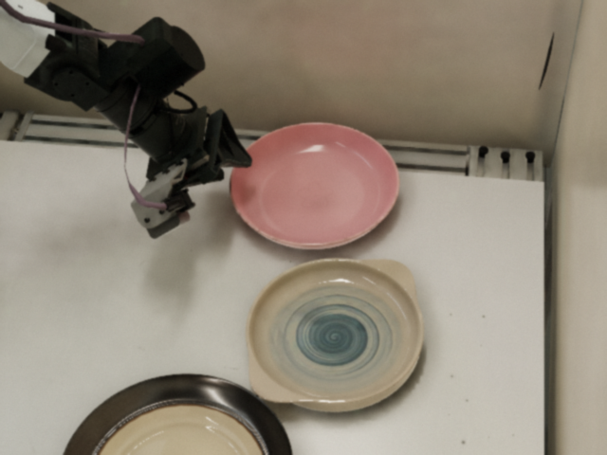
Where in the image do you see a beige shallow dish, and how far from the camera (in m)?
(340, 344), 1.154 m

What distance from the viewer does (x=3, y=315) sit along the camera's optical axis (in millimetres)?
1212

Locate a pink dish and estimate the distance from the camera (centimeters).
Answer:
(321, 164), 134.1 centimeters

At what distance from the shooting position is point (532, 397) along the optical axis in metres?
1.115

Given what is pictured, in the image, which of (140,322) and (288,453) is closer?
(288,453)

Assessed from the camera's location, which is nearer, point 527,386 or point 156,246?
point 527,386

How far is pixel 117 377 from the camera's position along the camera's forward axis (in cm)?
115.1

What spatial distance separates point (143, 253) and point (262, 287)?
0.488ft

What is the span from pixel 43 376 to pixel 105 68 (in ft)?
1.084

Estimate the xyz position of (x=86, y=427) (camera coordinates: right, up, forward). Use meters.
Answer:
(-0.213, -0.197, 1.076)

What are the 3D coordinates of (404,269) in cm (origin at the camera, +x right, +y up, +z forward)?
(11.0, -4.6, 119.4)

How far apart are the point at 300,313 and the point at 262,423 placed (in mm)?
150

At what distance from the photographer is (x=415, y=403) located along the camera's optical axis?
111.6cm

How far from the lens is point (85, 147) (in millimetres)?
1385

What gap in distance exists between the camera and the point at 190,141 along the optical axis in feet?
3.885

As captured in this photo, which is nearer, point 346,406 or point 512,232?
point 346,406

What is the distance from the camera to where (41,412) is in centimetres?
112.6

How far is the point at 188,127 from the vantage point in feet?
3.907

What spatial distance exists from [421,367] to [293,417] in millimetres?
146
